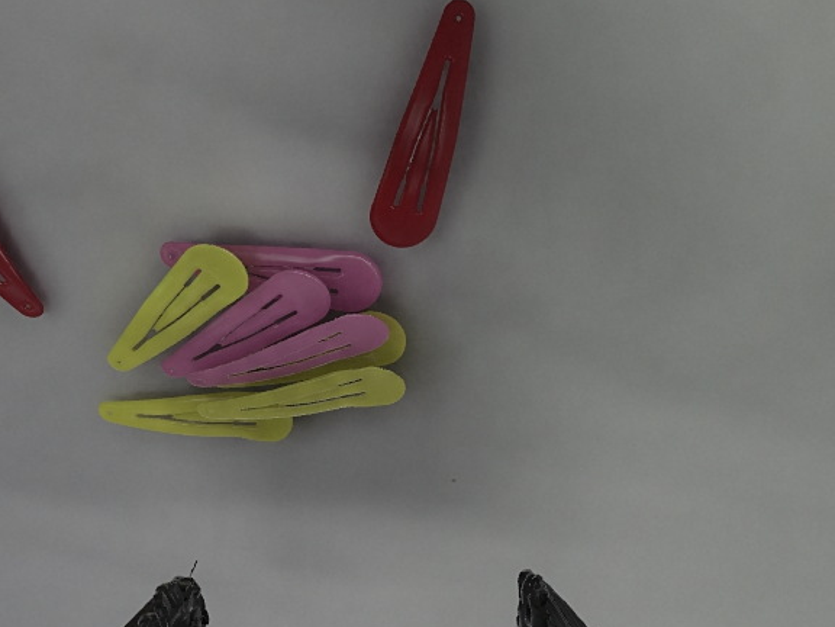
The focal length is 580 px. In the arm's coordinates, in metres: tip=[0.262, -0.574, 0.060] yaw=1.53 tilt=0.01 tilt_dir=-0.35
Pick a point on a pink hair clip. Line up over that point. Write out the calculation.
Pink hair clip: at (364, 337)
Going straight down, the gripper lands at: (361, 446)
Gap right in the image ~ 0.002 m
Gap up in the image ~ 0.035 m
Image right, in the arm's axes = (cos(yaw), sin(yaw)) = (cos(1.53), sin(1.53)) = (0.041, 0.999)
Image up, in the arm's axes = (-sin(yaw), cos(yaw)) = (-0.999, 0.041)
Move = gap right * image right + gap up * image up = 0.002 * (0.041, 0.999) + 0.035 * (-0.999, 0.041) = (-0.035, 0.003) m
Goal = tip + move = (0.262, -0.574) + (-0.035, 0.003) = (0.227, -0.571) m
Distance to move = sqrt((-0.035)**2 + 0.003**2) = 0.035 m
Lined up before the move (within 0.02 m)? 0.035 >= 0.02, so no
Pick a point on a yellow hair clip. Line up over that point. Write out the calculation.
Yellow hair clip: at (376, 383)
Going straight down, the gripper lands at: (361, 446)
Gap right in the image ~ 0.004 m
Gap up in the image ~ 0.022 m
Image right, in the arm's axes = (cos(yaw), sin(yaw)) = (cos(1.53), sin(1.53)) = (0.041, 0.999)
Image up, in the arm's axes = (-sin(yaw), cos(yaw)) = (-0.999, 0.041)
Move = gap right * image right + gap up * image up = 0.004 * (0.041, 0.999) + 0.022 * (-0.999, 0.041) = (-0.022, 0.005) m
Goal = tip + move = (0.262, -0.574) + (-0.022, 0.005) = (0.240, -0.569) m
Distance to move = sqrt((-0.022)**2 + 0.005**2) = 0.023 m
Lined up before the move (within 0.02 m)? 0.023 >= 0.02, so no
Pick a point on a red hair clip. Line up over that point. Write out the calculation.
Red hair clip: at (448, 47)
Going straight down, the gripper lands at: (361, 446)
Gap right in the image ~ 0.016 m
Gap up in the image ~ 0.087 m
Image right, in the arm's axes = (cos(yaw), sin(yaw)) = (cos(1.53), sin(1.53)) = (0.041, 0.999)
Image up, in the arm's axes = (-sin(yaw), cos(yaw)) = (-0.999, 0.041)
Move = gap right * image right + gap up * image up = 0.016 * (0.041, 0.999) + 0.087 * (-0.999, 0.041) = (-0.086, 0.020) m
Goal = tip + move = (0.262, -0.574) + (-0.086, 0.020) = (0.176, -0.554) m
Distance to move = sqrt((-0.086)**2 + 0.020**2) = 0.088 m
Lined up before the move (within 0.02 m)? 0.088 >= 0.02, so no
